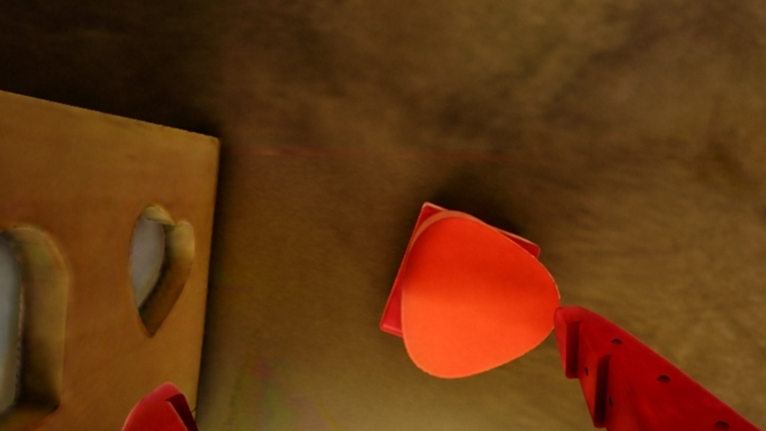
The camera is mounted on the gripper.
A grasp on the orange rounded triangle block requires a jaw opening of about 35 mm.
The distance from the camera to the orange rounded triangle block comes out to 140 mm.
